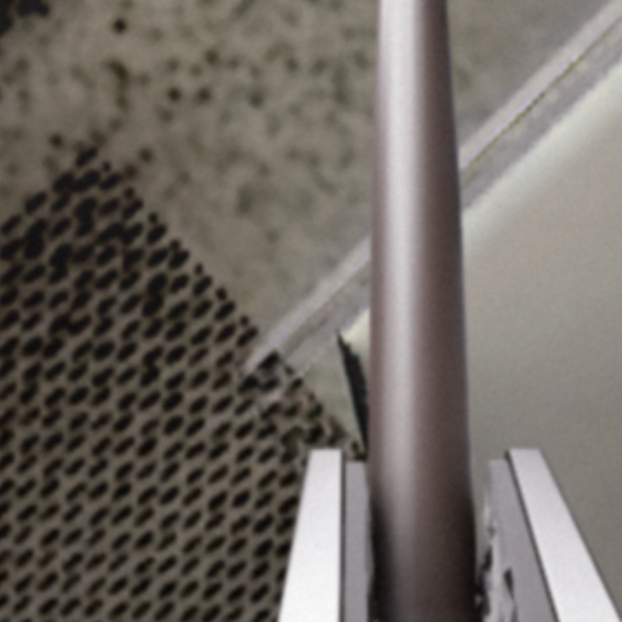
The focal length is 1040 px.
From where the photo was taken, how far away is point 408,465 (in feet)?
0.369

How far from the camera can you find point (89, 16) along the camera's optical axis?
0.937 ft

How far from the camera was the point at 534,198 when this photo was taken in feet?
0.937

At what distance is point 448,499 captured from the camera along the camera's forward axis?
0.112 metres

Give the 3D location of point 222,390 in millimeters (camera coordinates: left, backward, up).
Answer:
(24, -282, -22)

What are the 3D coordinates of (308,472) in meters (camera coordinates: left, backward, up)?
(0.000, -0.108, -0.017)

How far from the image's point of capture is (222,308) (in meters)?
0.283

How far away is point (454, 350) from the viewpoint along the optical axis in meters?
0.117

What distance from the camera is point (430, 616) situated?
0.107 m

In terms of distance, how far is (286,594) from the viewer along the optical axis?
0.287ft

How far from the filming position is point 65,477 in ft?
0.919

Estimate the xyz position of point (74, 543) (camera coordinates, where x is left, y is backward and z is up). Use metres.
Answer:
(0.064, -0.279, -0.063)
